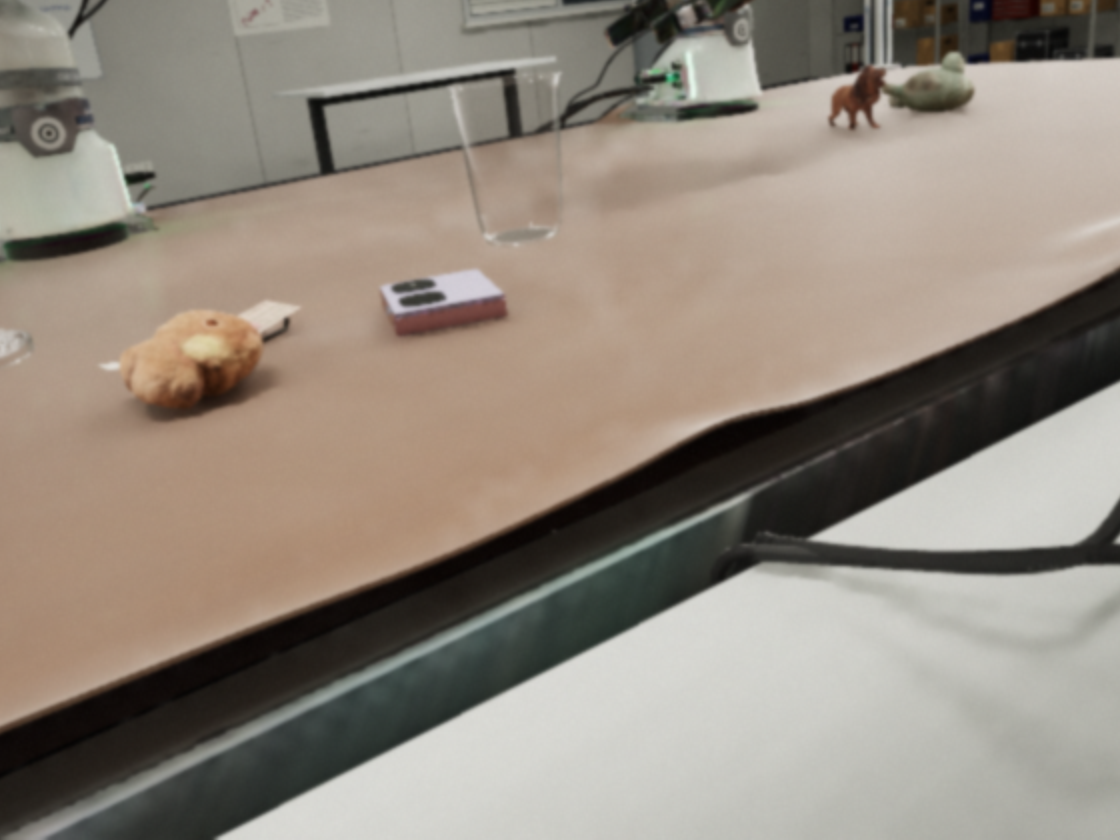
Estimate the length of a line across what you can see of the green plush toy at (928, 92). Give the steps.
Actual size: about 10.1 cm
Edge pixels: (896, 109), (963, 75)
Size in the image = sqrt((963 - 896)^2 + (109 - 75)^2) = 75 px
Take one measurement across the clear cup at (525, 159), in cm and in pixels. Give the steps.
Actual size: about 8.0 cm
Edge pixels: (466, 166), (559, 155)
Size in the image = sqrt((559 - 466)^2 + (166 - 155)^2) = 94 px
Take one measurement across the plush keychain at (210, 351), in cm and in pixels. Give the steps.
Actual size: about 5.0 cm
Edge pixels: (185, 312), (233, 385)
Size in the image = sqrt((233 - 185)^2 + (385 - 312)^2) = 87 px
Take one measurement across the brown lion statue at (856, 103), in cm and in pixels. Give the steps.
Actual size: about 7.6 cm
Edge pixels: (852, 129), (861, 72)
Size in the image = sqrt((861 - 852)^2 + (129 - 72)^2) = 58 px
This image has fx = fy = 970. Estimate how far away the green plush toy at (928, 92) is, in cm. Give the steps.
Distance from the camera = focal length * actual size / size in the image = 970 * 10.1 / 75 = 130.6 cm
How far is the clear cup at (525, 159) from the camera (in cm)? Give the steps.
Distance from the camera = focal length * actual size / size in the image = 970 * 8.0 / 94 = 82.6 cm
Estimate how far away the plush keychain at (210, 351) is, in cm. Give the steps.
Distance from the camera = focal length * actual size / size in the image = 970 * 5.0 / 87 = 55.7 cm
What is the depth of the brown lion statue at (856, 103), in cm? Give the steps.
Distance from the camera = focal length * actual size / size in the image = 970 * 7.6 / 58 = 127.1 cm
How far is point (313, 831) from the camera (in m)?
0.257
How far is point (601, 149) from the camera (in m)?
1.409
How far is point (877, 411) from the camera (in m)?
0.442
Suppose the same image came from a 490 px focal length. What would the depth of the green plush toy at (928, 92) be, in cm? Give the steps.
Distance from the camera = focal length * actual size / size in the image = 490 * 10.1 / 75 = 66.0 cm
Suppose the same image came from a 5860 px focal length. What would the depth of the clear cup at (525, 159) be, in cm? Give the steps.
Distance from the camera = focal length * actual size / size in the image = 5860 * 8.0 / 94 = 498.7 cm
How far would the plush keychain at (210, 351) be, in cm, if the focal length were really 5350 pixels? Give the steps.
Distance from the camera = focal length * actual size / size in the image = 5350 * 5.0 / 87 = 307.5 cm
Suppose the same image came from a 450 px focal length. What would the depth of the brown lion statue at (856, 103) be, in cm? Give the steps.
Distance from the camera = focal length * actual size / size in the image = 450 * 7.6 / 58 = 59.0 cm
